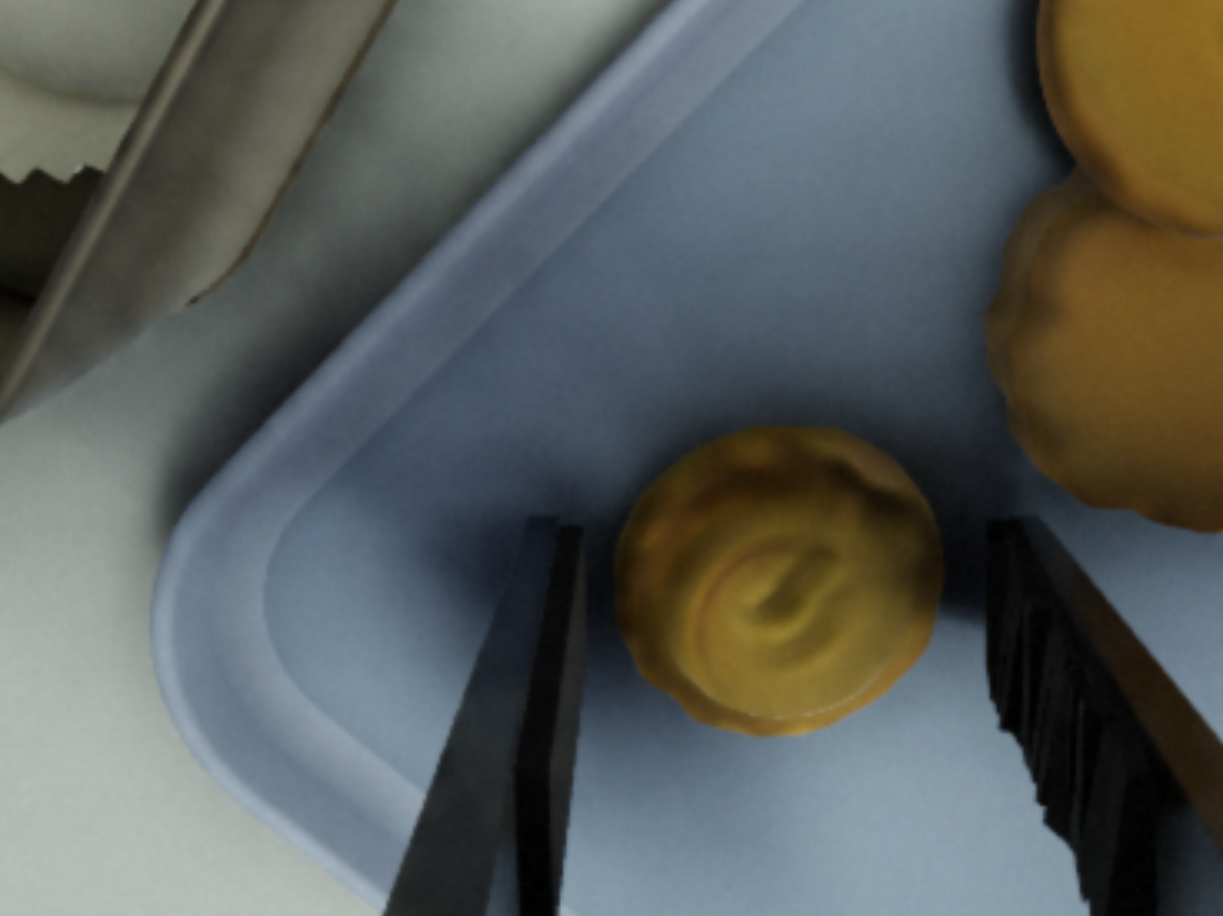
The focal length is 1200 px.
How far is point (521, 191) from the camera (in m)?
0.131
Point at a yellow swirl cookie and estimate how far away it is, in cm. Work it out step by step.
Location: (781, 531)
Opposite edges: (616, 581), (942, 581)
Span in pixels = 942 - 616 = 326 px
Real span ≈ 4.0 cm
Distance from the camera = focal length * real span / span in pixels = 1200 * 4.0 / 326 = 14.7 cm
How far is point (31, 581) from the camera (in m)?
0.161
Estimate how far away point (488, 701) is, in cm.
11.0
